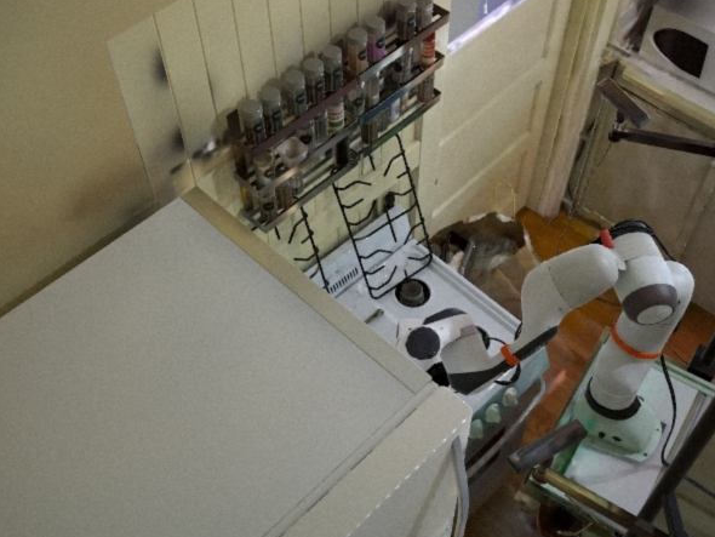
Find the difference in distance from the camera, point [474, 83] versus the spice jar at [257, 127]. The depth of point [474, 83] exceeds that of the spice jar at [257, 127] by 1.03 m.
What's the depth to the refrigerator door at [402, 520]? The depth of the refrigerator door at [402, 520] is 1.45 m.
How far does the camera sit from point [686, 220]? The z-distance from the camera to point [686, 220] is 3.22 m.
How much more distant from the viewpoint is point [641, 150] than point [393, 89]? The difference in camera distance, point [641, 150] minus point [393, 89], is 1.11 m.
